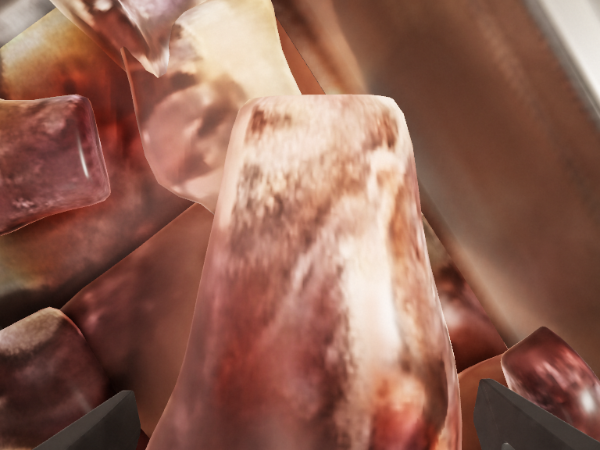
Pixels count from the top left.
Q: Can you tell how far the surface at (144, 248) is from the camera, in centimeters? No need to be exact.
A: 22 cm
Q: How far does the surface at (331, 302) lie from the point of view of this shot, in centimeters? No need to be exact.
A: 11 cm
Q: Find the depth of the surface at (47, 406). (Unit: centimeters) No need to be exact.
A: 20 cm
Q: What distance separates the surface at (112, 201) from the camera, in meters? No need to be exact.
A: 0.24 m
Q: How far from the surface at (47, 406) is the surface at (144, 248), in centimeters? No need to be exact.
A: 9 cm
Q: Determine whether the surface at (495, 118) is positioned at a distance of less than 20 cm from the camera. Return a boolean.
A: True
